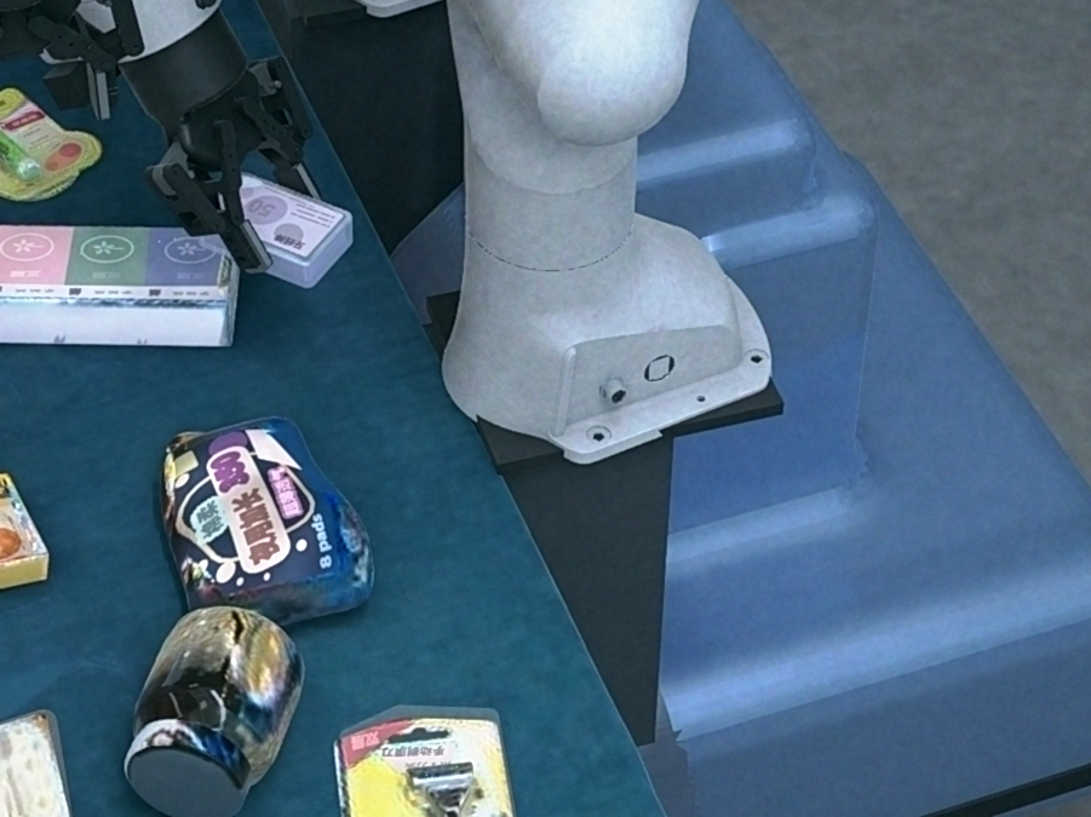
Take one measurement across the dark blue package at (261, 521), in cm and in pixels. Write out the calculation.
Actual size ≈ 11.7 cm
Edges: (169, 544), (348, 501)
Size in the image = sqrt((348 - 169)^2 + (544 - 501)^2) = 184 px
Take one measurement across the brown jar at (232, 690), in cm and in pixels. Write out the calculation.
Actual size ≈ 8.7 cm
Edges: (156, 659), (292, 715)
Size in the image = sqrt((292 - 156)^2 + (715 - 659)^2) = 147 px
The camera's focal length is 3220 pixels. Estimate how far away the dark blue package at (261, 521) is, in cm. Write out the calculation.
Depth = focal length * actual size / size in the image = 3220 * 11.7 / 184 = 204.8 cm
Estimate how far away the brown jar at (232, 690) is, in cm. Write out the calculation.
Depth = focal length * actual size / size in the image = 3220 * 8.7 / 147 = 190.6 cm
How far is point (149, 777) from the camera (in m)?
1.886
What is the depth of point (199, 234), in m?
2.081
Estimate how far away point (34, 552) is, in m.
2.039
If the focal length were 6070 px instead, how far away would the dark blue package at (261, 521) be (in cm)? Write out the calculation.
Depth = focal length * actual size / size in the image = 6070 * 11.7 / 184 = 386.0 cm
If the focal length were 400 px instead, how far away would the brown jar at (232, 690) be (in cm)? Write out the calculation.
Depth = focal length * actual size / size in the image = 400 * 8.7 / 147 = 23.7 cm
